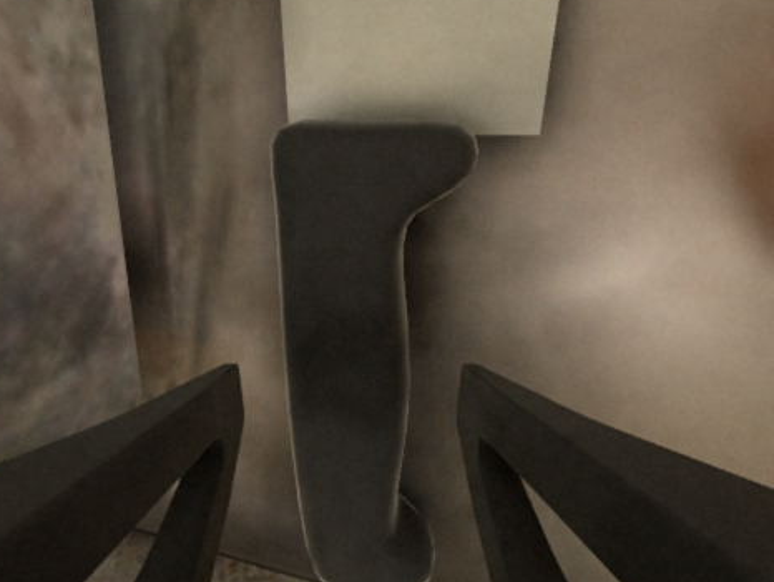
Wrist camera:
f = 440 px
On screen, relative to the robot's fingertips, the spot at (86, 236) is higher.
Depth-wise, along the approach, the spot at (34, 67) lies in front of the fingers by 0.008 m.
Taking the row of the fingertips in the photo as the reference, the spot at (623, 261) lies above it.
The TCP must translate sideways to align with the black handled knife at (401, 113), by 0.009 m to the right.
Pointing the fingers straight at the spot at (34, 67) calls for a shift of 0.053 m to the left and 0.060 m up.
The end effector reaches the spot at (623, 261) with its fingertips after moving 0.058 m to the right, 0.023 m up and 0.013 m forward.
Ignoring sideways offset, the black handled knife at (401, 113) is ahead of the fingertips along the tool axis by 0.011 m.
